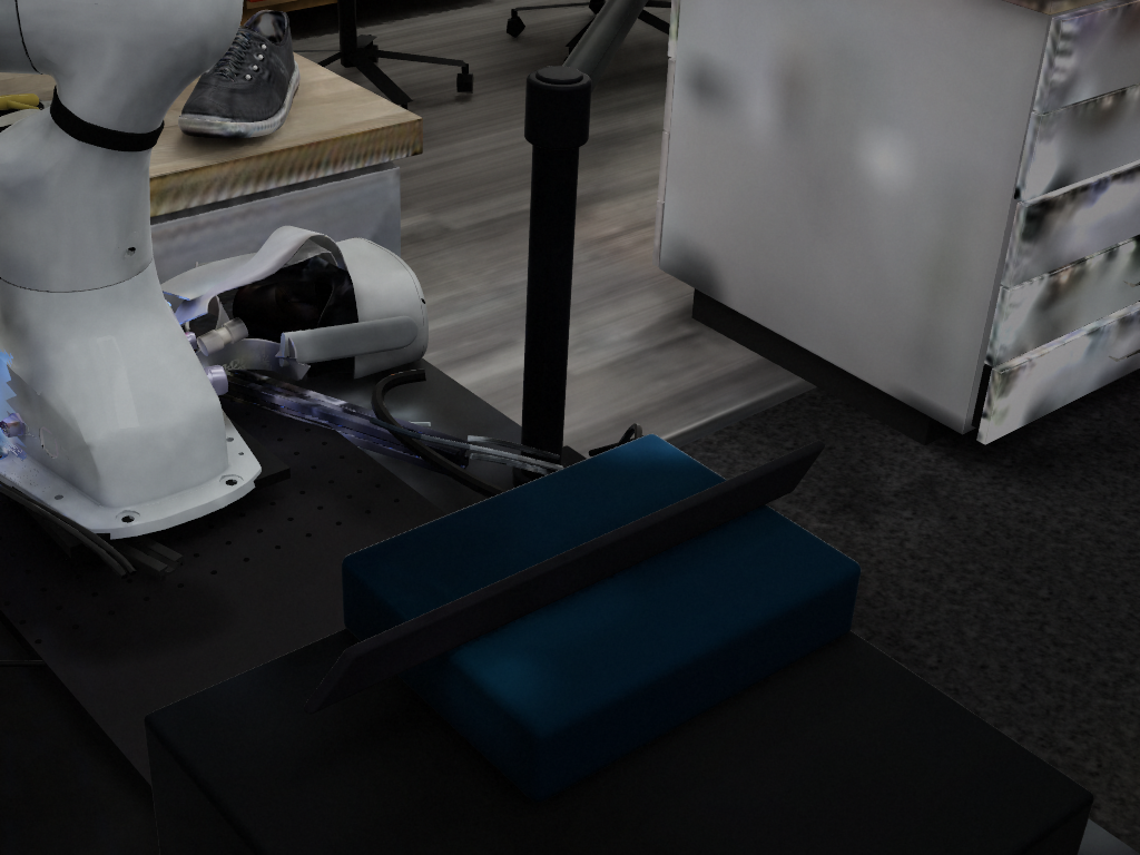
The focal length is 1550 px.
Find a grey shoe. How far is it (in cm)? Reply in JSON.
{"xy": [266, 98], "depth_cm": 150.0}
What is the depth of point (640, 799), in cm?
75.7
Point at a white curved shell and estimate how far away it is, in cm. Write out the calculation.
Position in the image: (300, 269)
Edges: (178, 307), (423, 298)
Apparent size = √((423 - 178)² + (307 - 298)²) = 245 px
Real size ≈ 20.7 cm
Depth = focal length · real size / apparent size = 1550 · 20.7 / 245 = 131.0 cm
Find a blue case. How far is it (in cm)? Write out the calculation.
Position in the image: (783, 605)
Edges: (466, 740), (854, 560)
Apparent size = √((854 - 466)² + (740 - 560)²) = 428 px
Real size ≈ 23.7 cm
Depth = focal length · real size / apparent size = 1550 · 23.7 / 428 = 85.8 cm
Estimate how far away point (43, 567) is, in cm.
106.6
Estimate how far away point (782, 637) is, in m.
0.828
